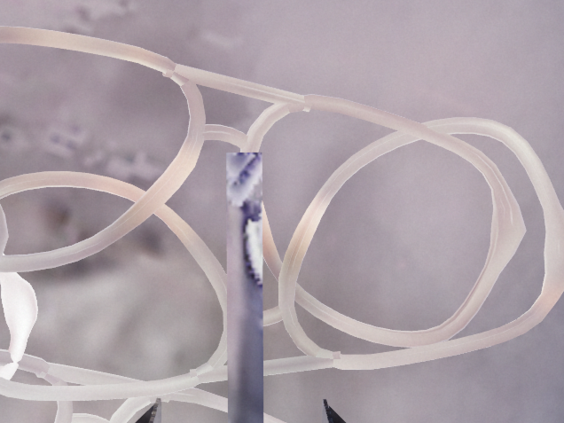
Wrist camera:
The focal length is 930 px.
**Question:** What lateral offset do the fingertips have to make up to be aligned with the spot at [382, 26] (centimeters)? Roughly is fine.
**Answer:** Right: 4 cm.

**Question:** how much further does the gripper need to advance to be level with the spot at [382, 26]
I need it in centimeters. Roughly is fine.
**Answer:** About 8 cm.

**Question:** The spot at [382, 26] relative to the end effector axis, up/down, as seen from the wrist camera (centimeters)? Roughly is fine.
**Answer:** Up: 7 cm.

